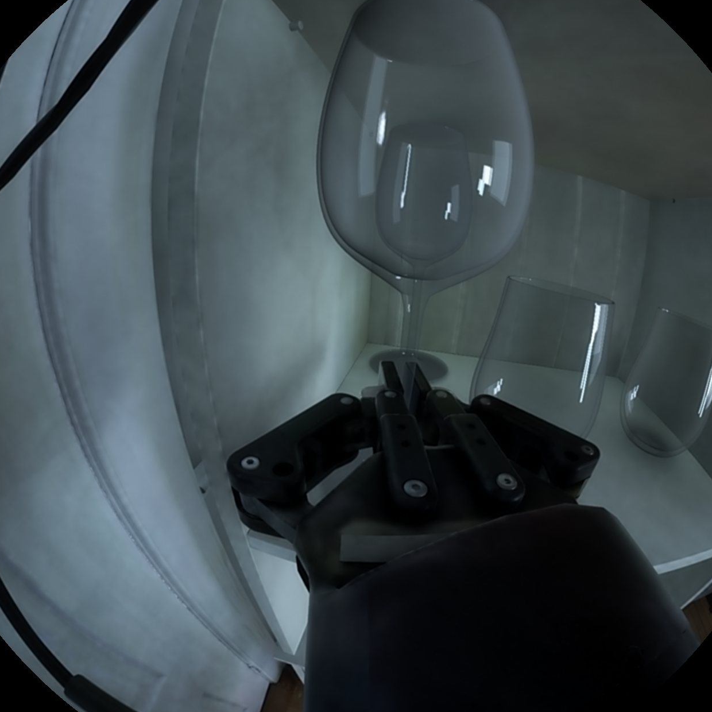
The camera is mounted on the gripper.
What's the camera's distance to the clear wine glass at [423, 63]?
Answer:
I'd estimate 0.063m.
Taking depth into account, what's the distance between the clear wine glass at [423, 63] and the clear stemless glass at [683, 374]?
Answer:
I'd say 0.246m.
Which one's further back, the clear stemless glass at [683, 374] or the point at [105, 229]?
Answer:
That would be the point at [105, 229].
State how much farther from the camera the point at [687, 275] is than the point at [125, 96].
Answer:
Around 0.042m deeper.
